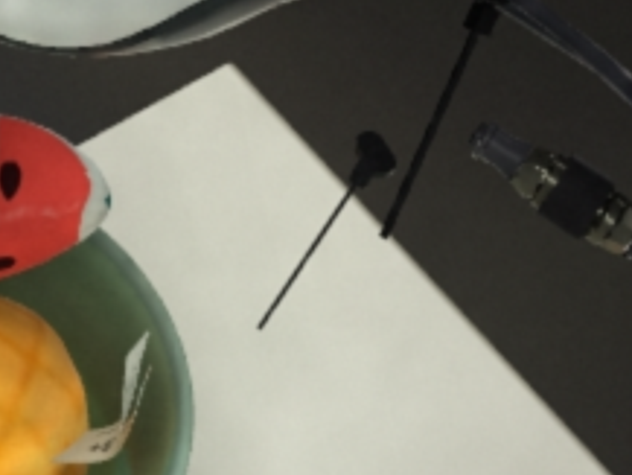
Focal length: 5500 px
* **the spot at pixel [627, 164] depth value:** 2.64 meters
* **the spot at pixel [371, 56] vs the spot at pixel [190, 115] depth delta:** 1.01 meters
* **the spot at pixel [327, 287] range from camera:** 1.62 meters
